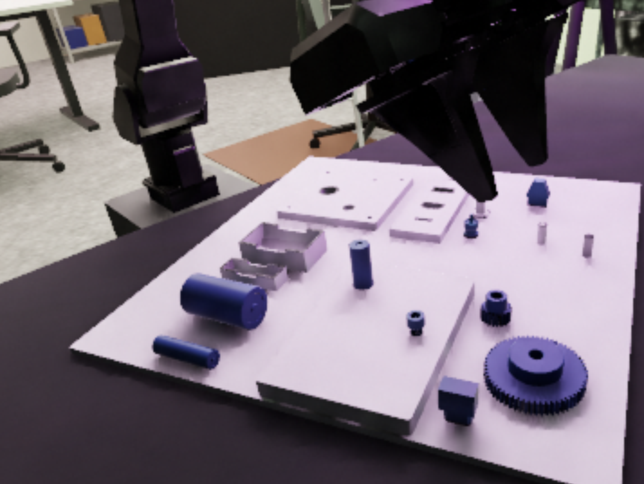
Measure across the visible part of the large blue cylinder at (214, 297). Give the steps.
True size ≈ 6.7 cm
Edges: (181, 289), (266, 311)
Size in pixels = √((266 − 181)² + (311 − 289)²) = 88 px
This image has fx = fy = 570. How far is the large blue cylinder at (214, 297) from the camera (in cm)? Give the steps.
Distance = focal length × true size / size in pixels = 570 × 6.7 / 88 = 43.4 cm
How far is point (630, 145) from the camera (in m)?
0.681
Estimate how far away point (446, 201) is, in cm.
56.2
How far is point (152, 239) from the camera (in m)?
0.578
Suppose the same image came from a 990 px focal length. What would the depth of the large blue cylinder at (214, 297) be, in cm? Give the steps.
Distance = focal length × true size / size in pixels = 990 × 6.7 / 88 = 75.4 cm
